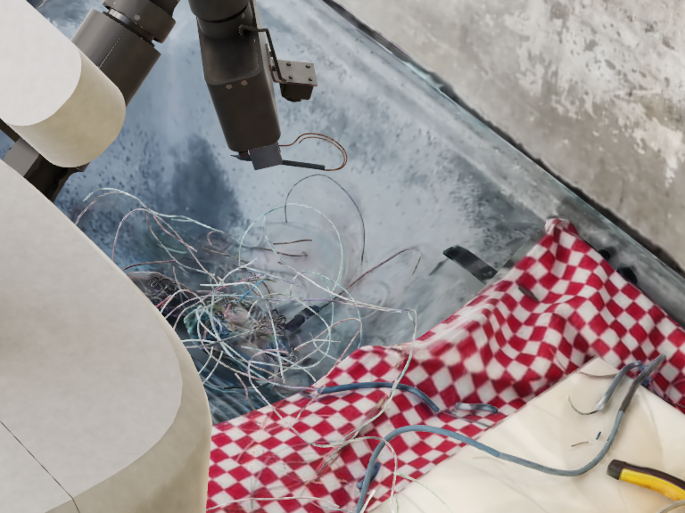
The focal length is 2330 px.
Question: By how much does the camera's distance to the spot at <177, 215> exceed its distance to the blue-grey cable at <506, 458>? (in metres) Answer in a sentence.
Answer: In this image, the spot at <177, 215> is behind the blue-grey cable at <506, 458> by roughly 0.40m.

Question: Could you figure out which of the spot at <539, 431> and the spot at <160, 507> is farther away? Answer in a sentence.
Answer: Of the spot at <539, 431> and the spot at <160, 507>, the more remote from the camera is the spot at <539, 431>.

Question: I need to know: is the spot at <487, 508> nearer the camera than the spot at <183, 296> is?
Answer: yes

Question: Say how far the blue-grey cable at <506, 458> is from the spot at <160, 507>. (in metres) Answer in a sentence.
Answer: The blue-grey cable at <506, 458> and the spot at <160, 507> sit about 0.73m from each other.

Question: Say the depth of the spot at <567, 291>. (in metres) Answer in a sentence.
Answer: The image puts the spot at <567, 291> at a depth of 1.90m.

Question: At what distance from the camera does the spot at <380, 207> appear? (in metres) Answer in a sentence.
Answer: The spot at <380, 207> has a depth from the camera of 2.12m.

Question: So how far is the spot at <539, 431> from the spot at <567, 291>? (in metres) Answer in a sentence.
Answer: The 3D distance between the spot at <539, 431> and the spot at <567, 291> comes to 0.15m.

